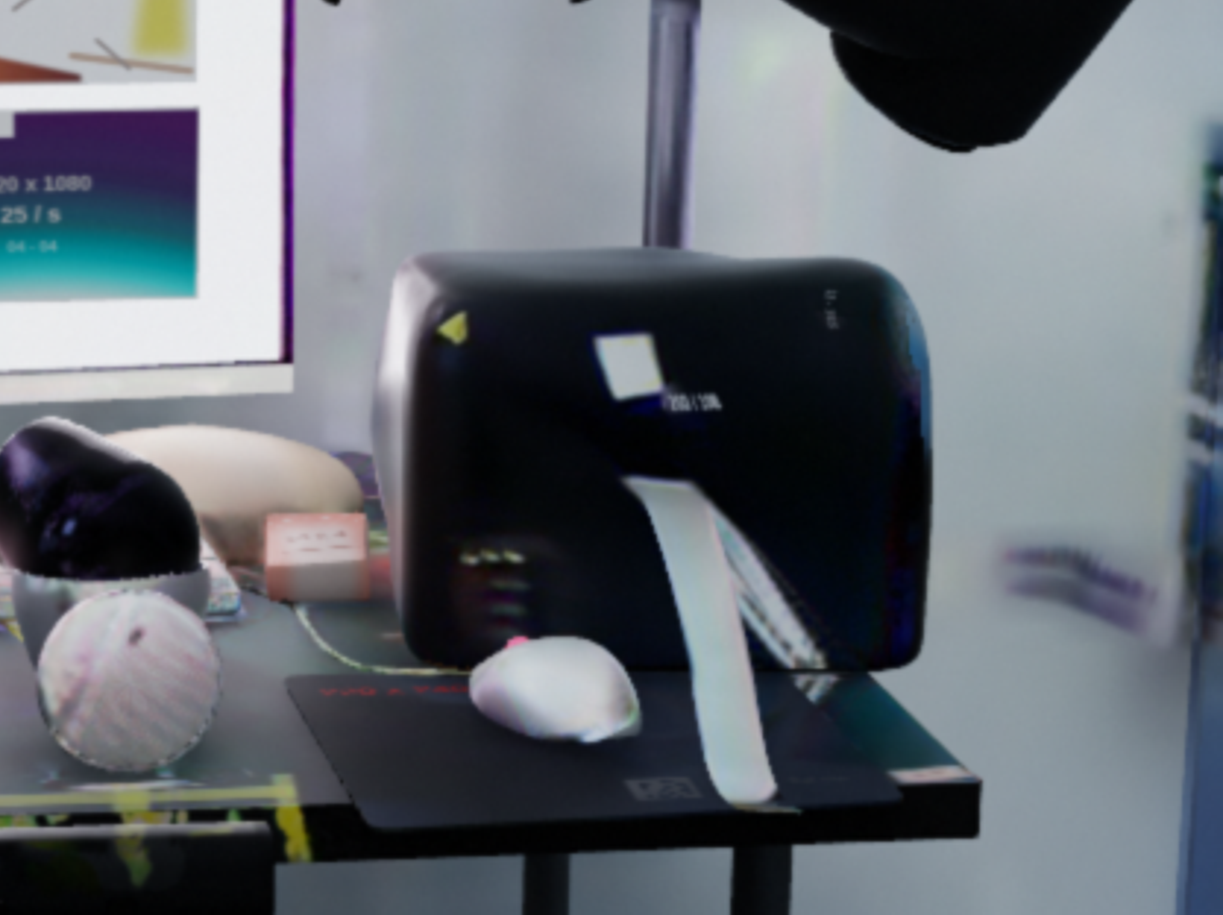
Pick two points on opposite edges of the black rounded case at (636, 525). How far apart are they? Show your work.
Real size ≈ 25.4 cm
Endpoints: (384, 513), (928, 540)
Size in the image = sqrt((928 - 384)^2 + (540 - 513)^2) = 545 px
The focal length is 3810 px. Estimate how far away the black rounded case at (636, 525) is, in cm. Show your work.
Depth = focal length * real size / size in the image = 3810 * 25.4 / 545 = 177.6 cm
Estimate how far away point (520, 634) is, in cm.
175.3
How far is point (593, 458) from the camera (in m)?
1.744
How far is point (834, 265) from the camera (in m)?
1.789
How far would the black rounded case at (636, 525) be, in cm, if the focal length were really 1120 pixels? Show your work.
Depth = focal length * real size / size in the image = 1120 * 25.4 / 545 = 52.2 cm
